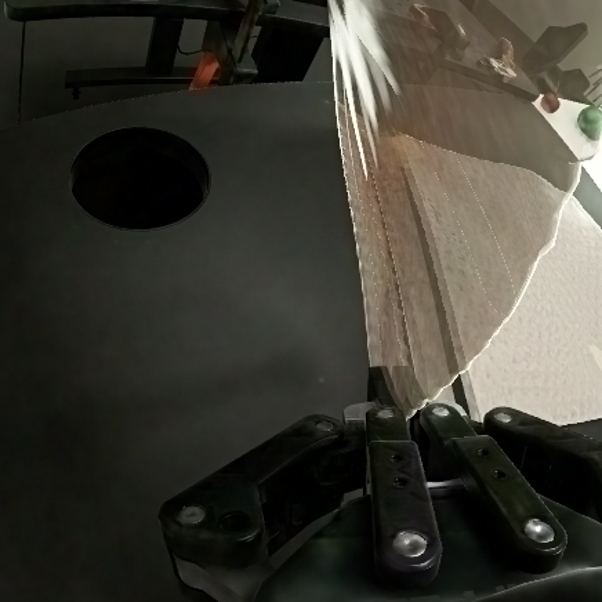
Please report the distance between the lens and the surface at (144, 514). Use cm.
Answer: approximately 14.2 cm
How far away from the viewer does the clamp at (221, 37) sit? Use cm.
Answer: approximately 35.0 cm
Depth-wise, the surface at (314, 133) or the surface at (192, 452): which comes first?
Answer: the surface at (192, 452)
